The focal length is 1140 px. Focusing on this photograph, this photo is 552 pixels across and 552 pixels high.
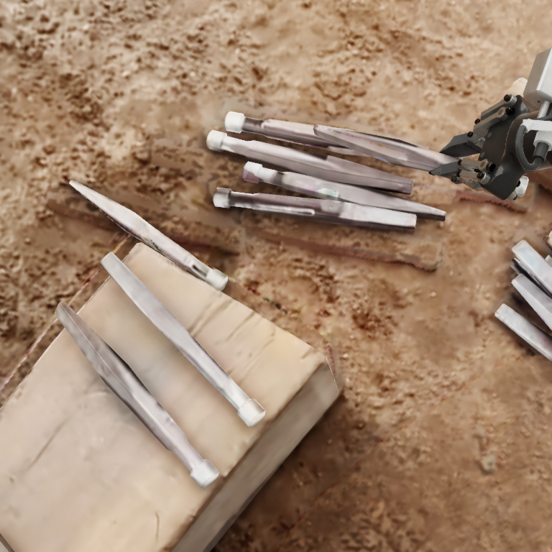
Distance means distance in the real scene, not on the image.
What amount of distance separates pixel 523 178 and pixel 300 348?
27.6 centimetres

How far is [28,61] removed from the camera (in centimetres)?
124.3

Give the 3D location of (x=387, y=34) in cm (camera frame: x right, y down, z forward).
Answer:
(11.9, -25.7, 121.6)

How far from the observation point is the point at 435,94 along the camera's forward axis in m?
1.188

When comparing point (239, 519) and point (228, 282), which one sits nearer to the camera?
point (239, 519)

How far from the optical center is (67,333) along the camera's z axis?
1.011 meters

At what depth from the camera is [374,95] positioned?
1.197m

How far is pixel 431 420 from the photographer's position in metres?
1.084

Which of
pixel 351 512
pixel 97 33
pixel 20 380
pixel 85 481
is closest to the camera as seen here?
pixel 85 481

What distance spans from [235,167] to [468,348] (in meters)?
0.305

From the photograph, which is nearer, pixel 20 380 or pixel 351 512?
pixel 351 512

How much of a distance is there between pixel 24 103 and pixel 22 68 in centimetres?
4.0

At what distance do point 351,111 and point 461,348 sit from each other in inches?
10.95

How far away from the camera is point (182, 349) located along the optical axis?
3.173 feet

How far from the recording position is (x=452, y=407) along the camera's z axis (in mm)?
1085

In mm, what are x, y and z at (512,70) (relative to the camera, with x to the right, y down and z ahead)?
(244, -213, 1184)

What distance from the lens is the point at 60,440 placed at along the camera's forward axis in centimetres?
97.7

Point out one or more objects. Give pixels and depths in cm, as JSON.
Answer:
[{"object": "grey tapered bar", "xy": [369, 145], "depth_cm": 110.0}]
